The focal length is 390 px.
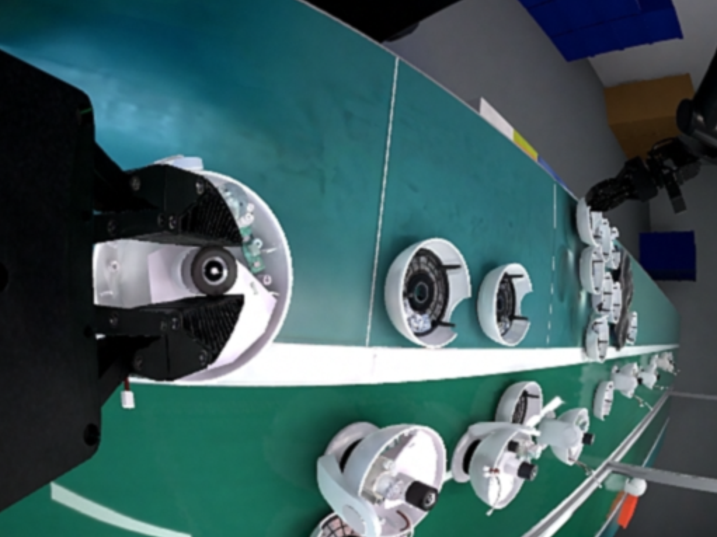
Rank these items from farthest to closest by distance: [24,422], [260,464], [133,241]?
[260,464], [133,241], [24,422]

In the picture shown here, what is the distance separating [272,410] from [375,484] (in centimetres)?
11.3

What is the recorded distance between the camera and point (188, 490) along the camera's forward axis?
0.27m

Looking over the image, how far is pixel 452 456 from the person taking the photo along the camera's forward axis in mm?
499

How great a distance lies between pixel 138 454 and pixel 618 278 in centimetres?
123.4

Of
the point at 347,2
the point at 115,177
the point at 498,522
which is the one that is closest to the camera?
the point at 115,177

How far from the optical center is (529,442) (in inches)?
18.84

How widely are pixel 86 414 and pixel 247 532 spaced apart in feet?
1.07

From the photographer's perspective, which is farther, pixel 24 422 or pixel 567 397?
pixel 567 397

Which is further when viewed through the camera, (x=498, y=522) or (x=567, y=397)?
(x=567, y=397)

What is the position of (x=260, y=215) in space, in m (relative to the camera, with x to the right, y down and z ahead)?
(-0.061, -0.033, 0.235)

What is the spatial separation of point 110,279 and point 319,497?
0.30 meters

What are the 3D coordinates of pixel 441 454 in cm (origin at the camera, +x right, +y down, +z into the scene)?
(8.5, 19.3, 36.4)

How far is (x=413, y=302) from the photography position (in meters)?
0.42

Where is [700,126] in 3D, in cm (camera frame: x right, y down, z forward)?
(64.4, -28.0, 50.1)

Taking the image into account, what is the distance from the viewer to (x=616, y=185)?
68.3cm

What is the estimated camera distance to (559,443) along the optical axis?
2.047 ft

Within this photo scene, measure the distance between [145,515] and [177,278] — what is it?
0.22 metres

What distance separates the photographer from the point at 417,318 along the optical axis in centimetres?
42.6

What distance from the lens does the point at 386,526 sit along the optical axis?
1.082 ft

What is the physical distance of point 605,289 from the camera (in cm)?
92.5

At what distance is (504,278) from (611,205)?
400mm
